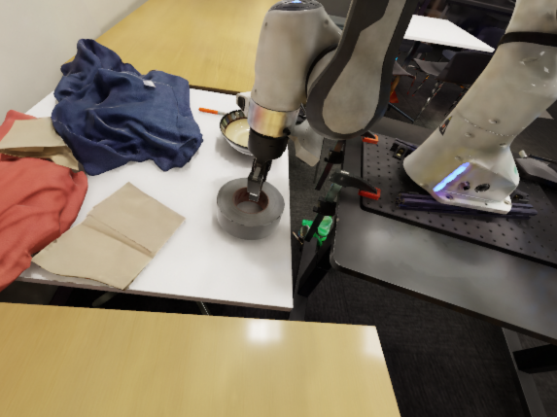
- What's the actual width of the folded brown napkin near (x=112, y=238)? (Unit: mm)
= 218
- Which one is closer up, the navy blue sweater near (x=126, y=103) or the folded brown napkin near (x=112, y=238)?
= folded brown napkin
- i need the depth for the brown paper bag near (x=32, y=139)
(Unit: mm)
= 535
